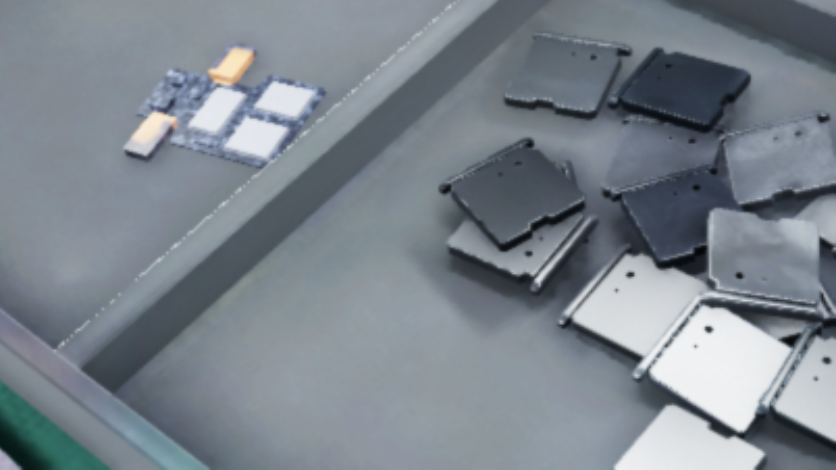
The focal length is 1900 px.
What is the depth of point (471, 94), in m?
0.75
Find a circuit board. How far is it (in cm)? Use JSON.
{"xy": [271, 115], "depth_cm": 75.9}
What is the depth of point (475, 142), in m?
0.73
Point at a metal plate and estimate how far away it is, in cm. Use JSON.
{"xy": [755, 252], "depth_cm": 64.5}
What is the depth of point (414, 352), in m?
0.66
